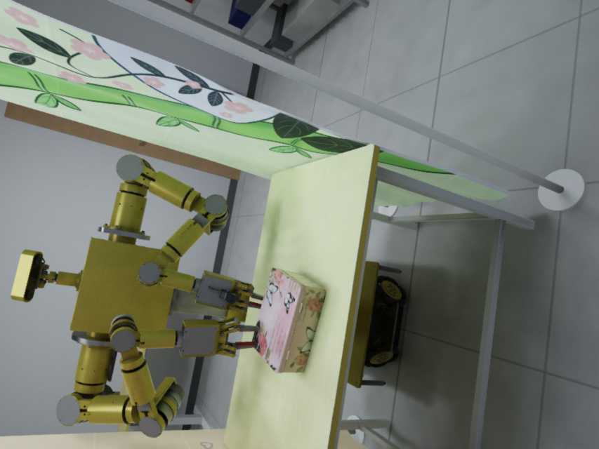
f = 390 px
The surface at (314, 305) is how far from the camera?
104 cm
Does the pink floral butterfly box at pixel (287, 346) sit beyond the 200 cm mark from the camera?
no
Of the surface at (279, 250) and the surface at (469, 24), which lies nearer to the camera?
the surface at (279, 250)
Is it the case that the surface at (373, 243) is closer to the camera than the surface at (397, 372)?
no
